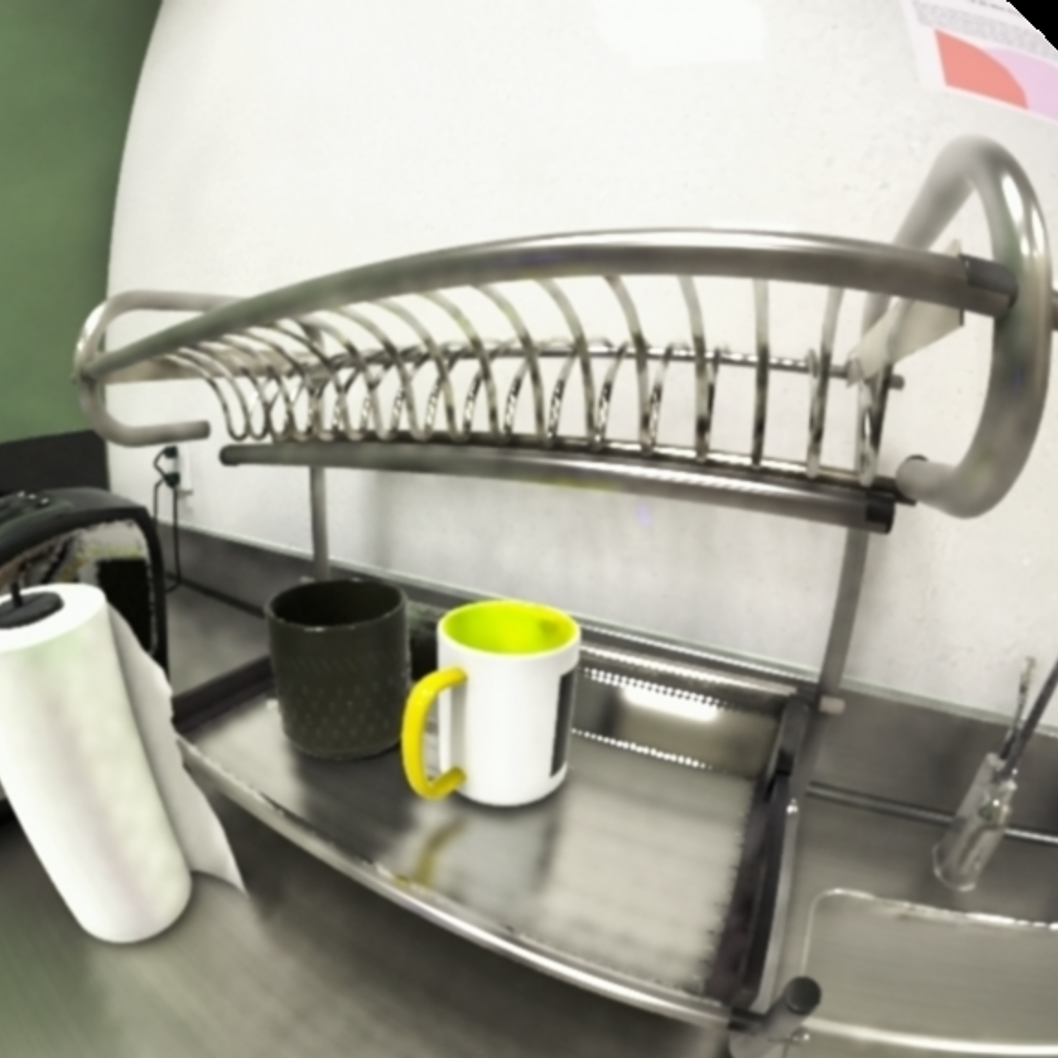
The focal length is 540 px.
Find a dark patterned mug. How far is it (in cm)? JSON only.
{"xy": [345, 692], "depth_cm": 33.2}
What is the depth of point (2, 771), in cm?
17.6
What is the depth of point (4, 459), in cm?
45.3
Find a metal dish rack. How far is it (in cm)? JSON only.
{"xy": [701, 843], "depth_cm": 27.7}
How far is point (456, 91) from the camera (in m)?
0.385
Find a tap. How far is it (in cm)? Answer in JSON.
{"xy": [968, 859], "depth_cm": 23.7}
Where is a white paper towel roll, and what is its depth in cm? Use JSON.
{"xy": [83, 736], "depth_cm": 19.5}
